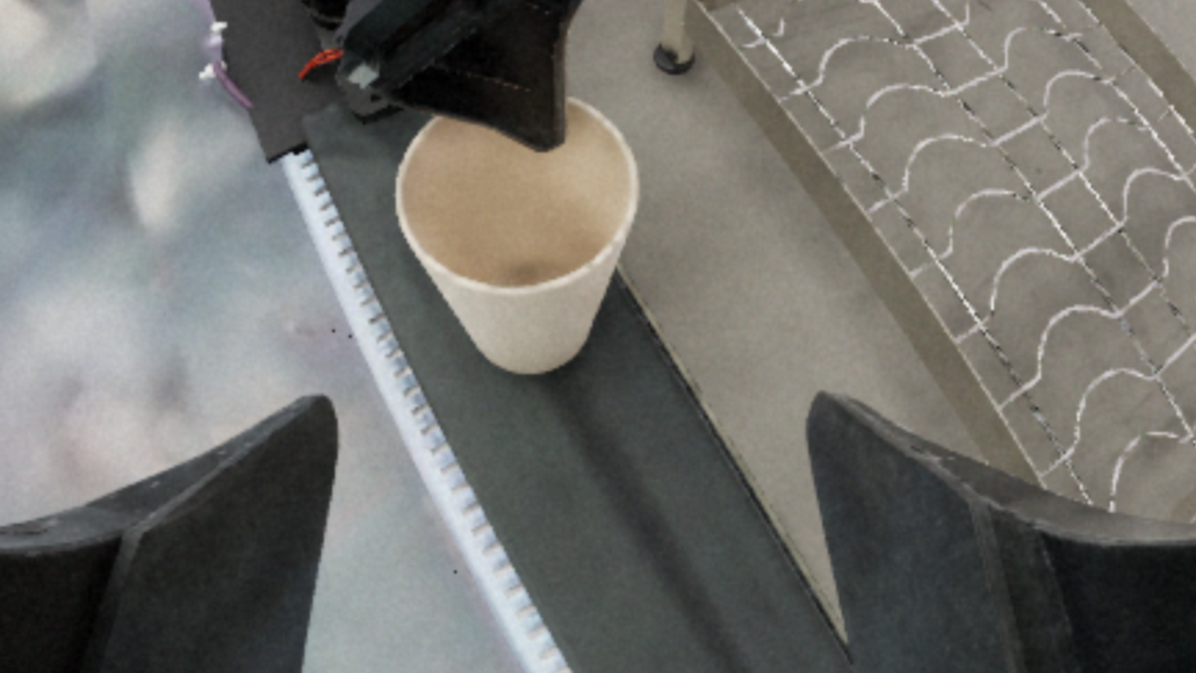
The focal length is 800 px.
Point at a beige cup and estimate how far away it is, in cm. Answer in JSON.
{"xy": [541, 245], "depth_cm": 39.1}
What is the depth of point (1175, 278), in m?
0.422
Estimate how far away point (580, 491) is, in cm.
36.9
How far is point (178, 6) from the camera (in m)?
0.486
